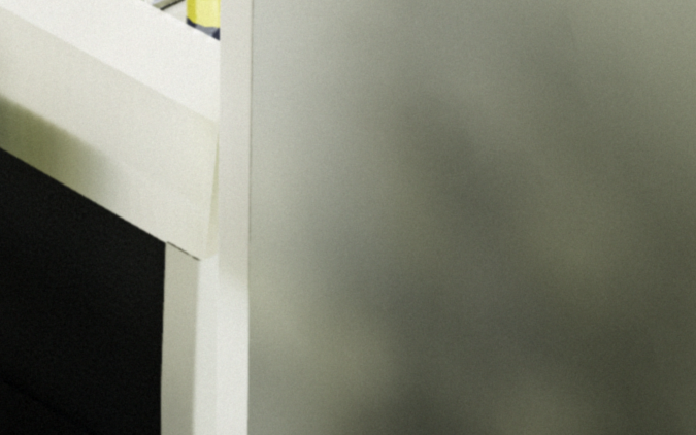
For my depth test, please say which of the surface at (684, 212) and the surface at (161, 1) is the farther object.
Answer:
I think the surface at (161, 1).
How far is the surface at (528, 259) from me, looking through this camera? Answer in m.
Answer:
Depth: 3.83 m.
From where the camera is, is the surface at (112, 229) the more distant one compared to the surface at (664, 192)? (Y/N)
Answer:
Y.
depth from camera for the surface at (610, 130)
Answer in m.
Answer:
The depth is 3.70 m.
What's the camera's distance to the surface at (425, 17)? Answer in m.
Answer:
I'd estimate 3.81 m.
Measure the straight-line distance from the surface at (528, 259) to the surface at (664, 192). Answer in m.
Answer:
My estimate is 0.19 m.
